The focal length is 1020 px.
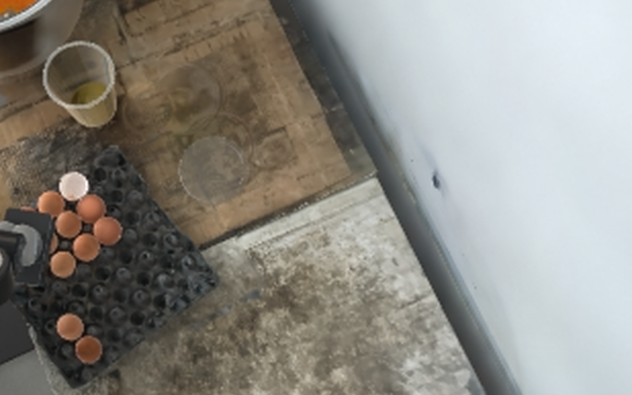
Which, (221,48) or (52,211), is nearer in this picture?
(52,211)

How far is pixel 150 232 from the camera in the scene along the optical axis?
1.567 metres

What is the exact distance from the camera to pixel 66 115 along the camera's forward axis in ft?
5.404

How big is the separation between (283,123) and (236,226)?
0.189 m

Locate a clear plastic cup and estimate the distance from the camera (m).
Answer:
(80, 89), 1.654 m

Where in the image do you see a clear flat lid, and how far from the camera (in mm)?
[213, 170], 1638 mm

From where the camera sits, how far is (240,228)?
5.341 feet

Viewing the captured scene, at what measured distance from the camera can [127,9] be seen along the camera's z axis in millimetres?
1705

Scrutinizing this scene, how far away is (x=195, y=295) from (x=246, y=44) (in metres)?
0.442

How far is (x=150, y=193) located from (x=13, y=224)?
12.78 inches

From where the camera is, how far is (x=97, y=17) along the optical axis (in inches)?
66.81

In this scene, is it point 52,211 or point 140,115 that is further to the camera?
point 140,115

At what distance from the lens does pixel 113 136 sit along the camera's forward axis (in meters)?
1.643

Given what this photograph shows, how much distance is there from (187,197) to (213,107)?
0.159 metres

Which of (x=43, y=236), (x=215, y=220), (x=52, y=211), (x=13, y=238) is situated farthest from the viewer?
(x=215, y=220)

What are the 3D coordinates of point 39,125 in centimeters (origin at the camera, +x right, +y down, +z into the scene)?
(-45.3, -11.8, 163.9)

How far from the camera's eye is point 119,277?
4.989 feet

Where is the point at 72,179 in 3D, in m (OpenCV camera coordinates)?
(-0.380, -0.029, 1.563)

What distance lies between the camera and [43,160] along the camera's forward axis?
162.4cm
